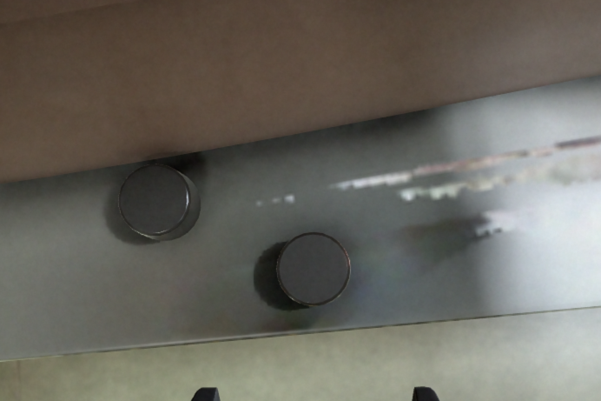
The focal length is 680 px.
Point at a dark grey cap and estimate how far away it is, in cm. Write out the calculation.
Location: (172, 203)
Edges: (122, 184), (196, 220)
Apparent size = sqrt((196 - 122)^2 + (220 - 184)^2) = 82 px
Physical size: about 1.9 cm
Depth = focal length * physical size / apparent size = 680 * 1.9 / 82 = 15.8 cm
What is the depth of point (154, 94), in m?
0.122
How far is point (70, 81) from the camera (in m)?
0.109
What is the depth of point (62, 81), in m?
0.109
